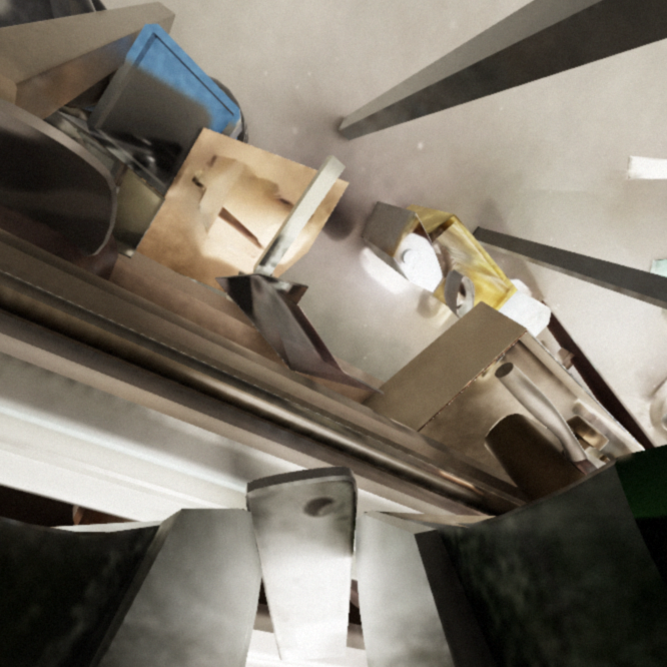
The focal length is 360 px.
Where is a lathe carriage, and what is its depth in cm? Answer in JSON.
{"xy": [553, 451], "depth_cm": 24.5}
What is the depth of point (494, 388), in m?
0.386
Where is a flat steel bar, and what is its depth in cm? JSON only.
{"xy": [312, 551], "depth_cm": 8.3}
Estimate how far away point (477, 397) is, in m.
0.389
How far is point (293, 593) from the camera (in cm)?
9.2
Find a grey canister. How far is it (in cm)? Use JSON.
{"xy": [395, 229], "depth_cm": 95.2}
